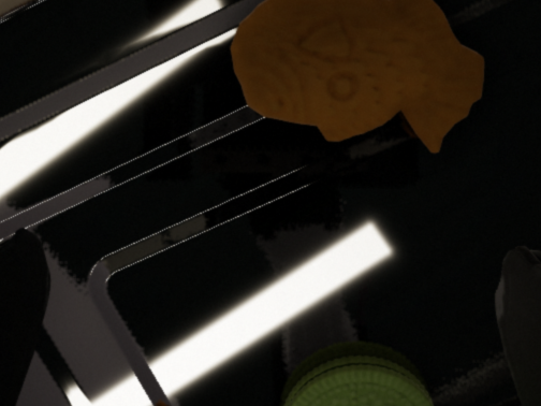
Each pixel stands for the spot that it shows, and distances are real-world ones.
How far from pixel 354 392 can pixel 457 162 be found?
6.7cm

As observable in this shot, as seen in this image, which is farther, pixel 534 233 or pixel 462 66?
pixel 534 233

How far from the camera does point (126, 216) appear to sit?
0.608 ft

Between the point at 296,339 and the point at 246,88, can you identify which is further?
the point at 296,339

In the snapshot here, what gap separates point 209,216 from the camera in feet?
0.605

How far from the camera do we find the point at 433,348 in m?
0.194

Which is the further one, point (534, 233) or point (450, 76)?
point (534, 233)

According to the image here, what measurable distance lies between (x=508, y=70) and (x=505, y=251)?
0.156ft

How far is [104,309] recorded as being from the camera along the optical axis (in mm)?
193

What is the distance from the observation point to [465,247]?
185 millimetres

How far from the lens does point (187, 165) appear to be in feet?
0.594

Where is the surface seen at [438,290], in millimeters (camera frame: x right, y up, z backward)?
(45, -24, -189)

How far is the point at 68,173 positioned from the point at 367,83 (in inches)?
3.17

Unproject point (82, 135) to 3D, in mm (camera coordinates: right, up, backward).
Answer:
(-48, 17, -178)

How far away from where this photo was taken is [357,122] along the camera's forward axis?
0.533 feet

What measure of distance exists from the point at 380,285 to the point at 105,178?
0.078 m

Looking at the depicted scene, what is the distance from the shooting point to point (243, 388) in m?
0.198
